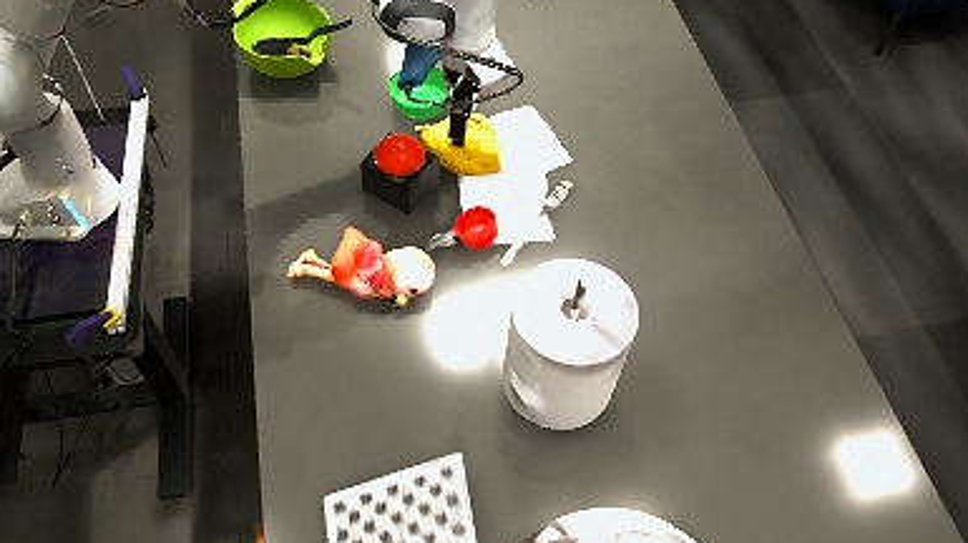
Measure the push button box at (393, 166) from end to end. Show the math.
Actual span ≈ 12.6 cm
Endpoints: (371, 150), (428, 193)
Span in pixels = √((428 - 371)² + (193 - 150)²) = 71 px
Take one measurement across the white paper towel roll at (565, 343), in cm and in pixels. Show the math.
Actual span ≈ 16.7 cm
Endpoints: (510, 321), (623, 366)
Span in pixels = √((623 - 510)² + (366 - 321)²) = 122 px
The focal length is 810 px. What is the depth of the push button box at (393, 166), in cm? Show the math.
Depth = focal length × actual span / span in pixels = 810 × 12.6 / 71 = 143.7 cm
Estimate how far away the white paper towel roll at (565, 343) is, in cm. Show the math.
Depth = focal length × actual span / span in pixels = 810 × 16.7 / 122 = 110.9 cm
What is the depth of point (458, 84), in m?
1.276
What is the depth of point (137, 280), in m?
1.443
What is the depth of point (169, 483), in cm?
197.1
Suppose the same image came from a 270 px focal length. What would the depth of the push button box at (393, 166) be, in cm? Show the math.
Depth = focal length × actual span / span in pixels = 270 × 12.6 / 71 = 47.9 cm
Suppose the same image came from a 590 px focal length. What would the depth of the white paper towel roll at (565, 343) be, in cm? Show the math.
Depth = focal length × actual span / span in pixels = 590 × 16.7 / 122 = 80.8 cm
